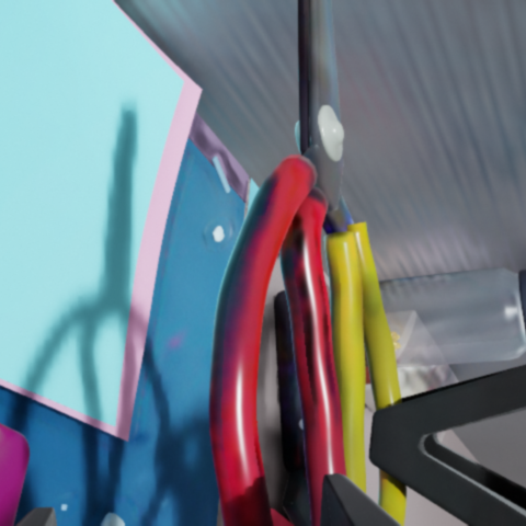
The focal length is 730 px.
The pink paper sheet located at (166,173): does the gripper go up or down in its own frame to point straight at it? down
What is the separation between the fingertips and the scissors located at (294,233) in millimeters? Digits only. 73
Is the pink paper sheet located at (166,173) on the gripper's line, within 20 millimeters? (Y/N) N
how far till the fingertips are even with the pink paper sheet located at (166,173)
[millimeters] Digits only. 315
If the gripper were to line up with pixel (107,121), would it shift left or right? left
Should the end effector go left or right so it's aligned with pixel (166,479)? left
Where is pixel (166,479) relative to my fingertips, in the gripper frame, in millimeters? 19 to the left, then 182 down, then 224 forward
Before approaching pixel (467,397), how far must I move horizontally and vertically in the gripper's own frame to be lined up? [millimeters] 71 to the right, then 32 down
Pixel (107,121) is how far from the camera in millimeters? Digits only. 368
